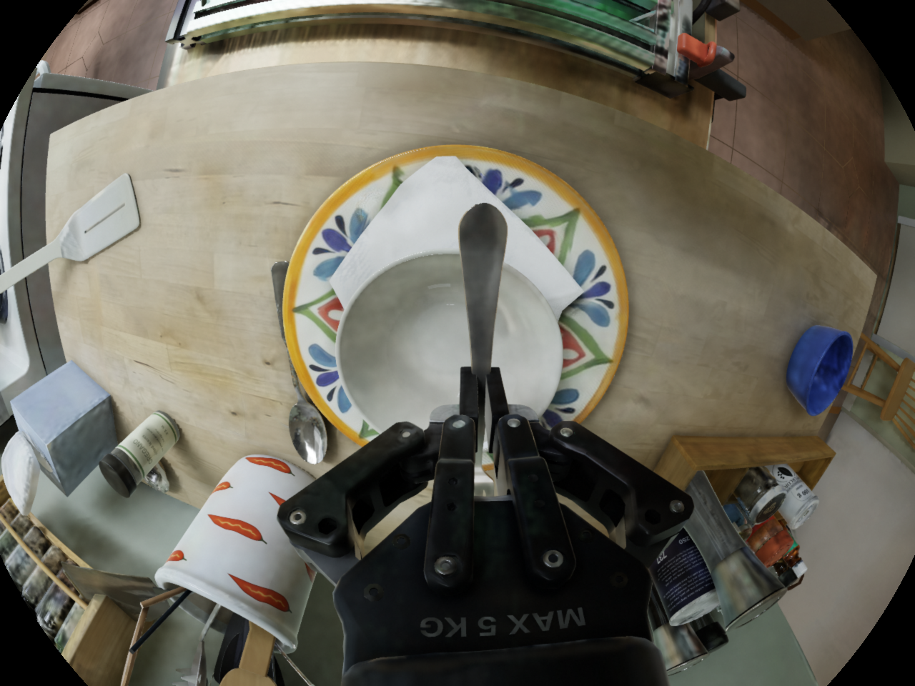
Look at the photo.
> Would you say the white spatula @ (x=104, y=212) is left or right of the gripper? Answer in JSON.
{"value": "left"}
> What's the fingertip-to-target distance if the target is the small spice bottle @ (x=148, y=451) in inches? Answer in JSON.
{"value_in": 14.6}
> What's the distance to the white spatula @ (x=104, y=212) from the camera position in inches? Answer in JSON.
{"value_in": 8.4}
